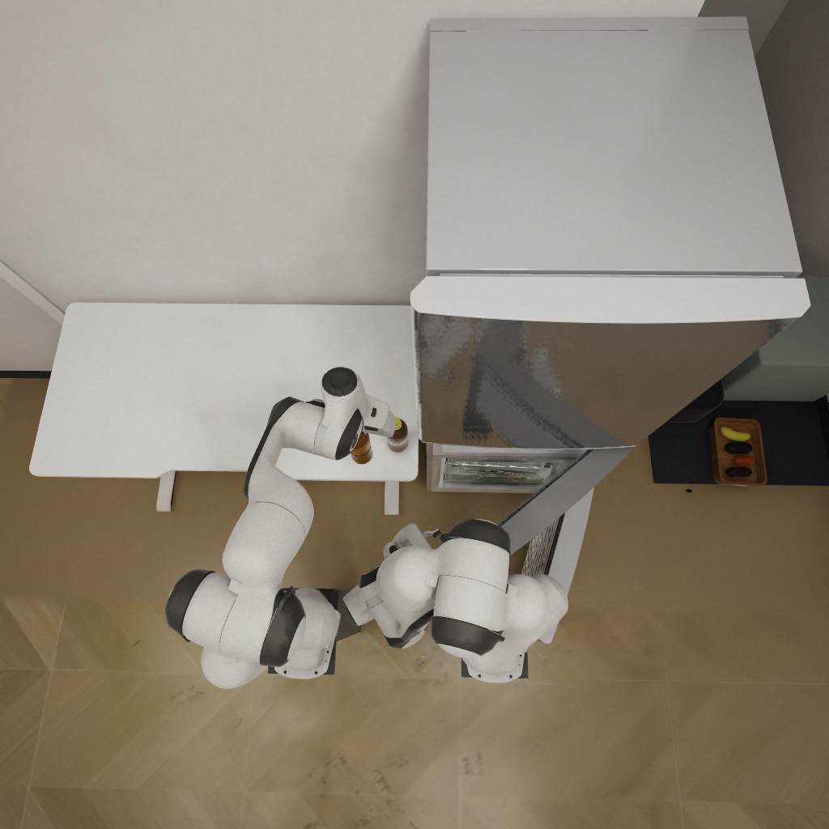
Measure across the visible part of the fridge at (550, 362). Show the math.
True size ≈ 54.7 cm
Endpoints: (413, 362), (739, 364)
Size in pixels = √((739 − 413)² + (364 − 362)²) = 326 px
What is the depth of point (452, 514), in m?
2.444
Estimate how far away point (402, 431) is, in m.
1.608
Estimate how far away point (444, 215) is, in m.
0.875
